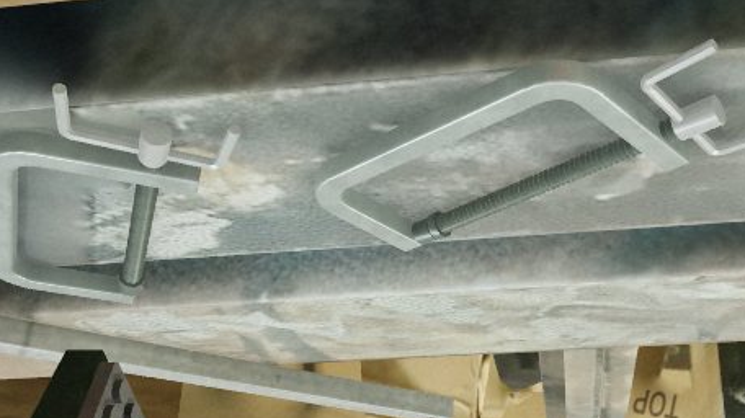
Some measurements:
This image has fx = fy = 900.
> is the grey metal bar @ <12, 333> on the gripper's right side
Nope.
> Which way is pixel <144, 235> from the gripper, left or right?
Left.
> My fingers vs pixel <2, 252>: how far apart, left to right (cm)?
Left by 17 centimetres.
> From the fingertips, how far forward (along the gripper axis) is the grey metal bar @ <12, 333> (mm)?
Approximately 168 millimetres.
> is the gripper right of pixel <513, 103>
Nope.
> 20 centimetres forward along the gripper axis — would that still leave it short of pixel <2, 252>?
Nope.
